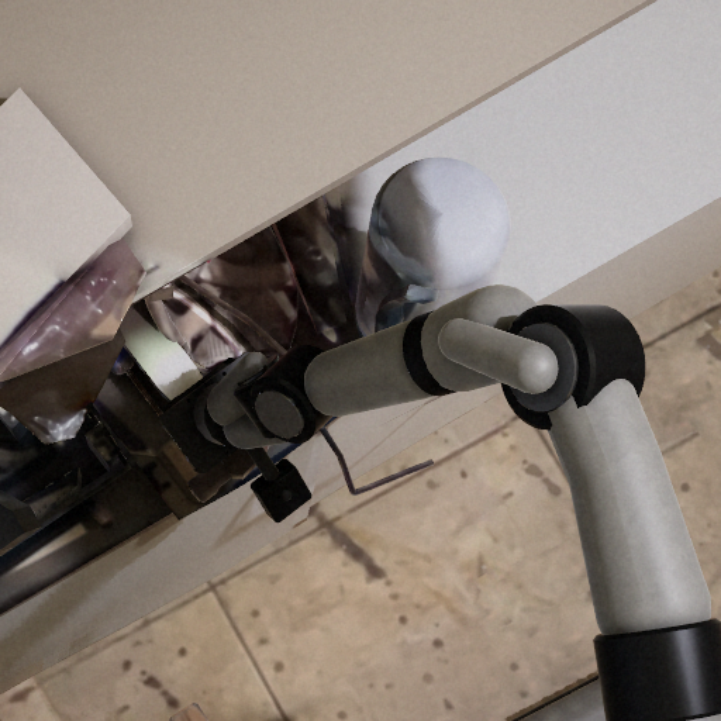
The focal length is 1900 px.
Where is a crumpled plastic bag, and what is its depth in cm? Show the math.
Position in the image: (83, 324)
Edges: (18, 420), (140, 285)
Span in the image = √((140 - 18)² + (420 - 285)²) = 182 px
Real span ≈ 13.7 cm
Distance from the camera = focal length × real span / span in the image = 1900 × 13.7 / 182 = 143.0 cm
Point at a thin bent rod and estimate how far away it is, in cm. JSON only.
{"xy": [345, 473], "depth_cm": 187.2}
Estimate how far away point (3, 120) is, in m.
1.413
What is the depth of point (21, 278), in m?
1.378
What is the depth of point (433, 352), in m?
1.399
